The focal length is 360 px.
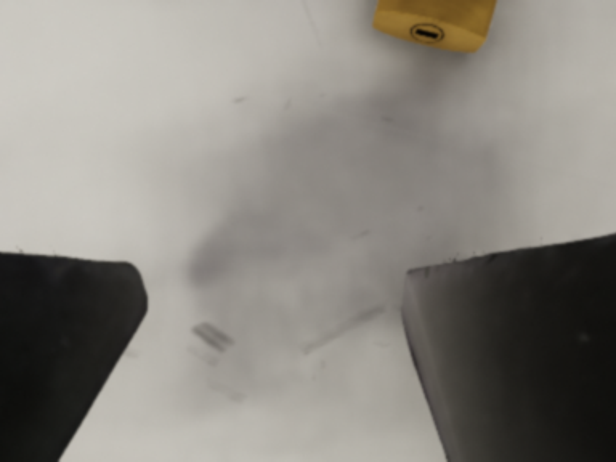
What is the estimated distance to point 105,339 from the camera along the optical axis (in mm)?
73

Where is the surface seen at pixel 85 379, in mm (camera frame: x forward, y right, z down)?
(67, -41, 27)

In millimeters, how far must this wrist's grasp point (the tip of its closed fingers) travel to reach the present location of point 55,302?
39

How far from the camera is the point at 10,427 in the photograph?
5.1 cm

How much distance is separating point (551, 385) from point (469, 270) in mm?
18

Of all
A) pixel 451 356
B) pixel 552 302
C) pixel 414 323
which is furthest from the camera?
pixel 414 323

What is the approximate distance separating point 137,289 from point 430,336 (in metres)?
0.07

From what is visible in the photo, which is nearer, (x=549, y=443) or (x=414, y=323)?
(x=549, y=443)

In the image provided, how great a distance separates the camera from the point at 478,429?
0.05 metres

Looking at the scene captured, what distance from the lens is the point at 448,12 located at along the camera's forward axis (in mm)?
88

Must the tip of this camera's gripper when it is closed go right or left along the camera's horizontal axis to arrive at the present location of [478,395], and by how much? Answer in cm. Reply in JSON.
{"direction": "right", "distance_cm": 3.2}

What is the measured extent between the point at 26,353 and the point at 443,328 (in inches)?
2.52

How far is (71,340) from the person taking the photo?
0.06 m

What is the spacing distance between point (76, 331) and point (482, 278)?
0.07 m

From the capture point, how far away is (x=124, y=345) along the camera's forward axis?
79 mm

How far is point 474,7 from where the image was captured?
0.09 metres

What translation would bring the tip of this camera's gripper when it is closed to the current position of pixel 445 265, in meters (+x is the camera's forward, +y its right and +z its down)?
(-0.024, 0.031, -0.001)

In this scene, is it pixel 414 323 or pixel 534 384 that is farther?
pixel 414 323

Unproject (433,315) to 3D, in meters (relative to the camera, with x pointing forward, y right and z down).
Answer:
(0.063, 0.023, 0.015)

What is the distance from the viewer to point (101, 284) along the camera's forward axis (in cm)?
7.1

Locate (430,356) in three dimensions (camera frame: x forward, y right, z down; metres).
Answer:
(0.066, 0.023, 0.023)

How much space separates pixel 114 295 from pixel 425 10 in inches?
3.88

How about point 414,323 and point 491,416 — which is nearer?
point 491,416

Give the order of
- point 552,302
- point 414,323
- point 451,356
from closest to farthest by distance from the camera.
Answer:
point 552,302, point 451,356, point 414,323

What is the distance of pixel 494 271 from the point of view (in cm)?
4.2

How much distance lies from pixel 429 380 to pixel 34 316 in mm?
67
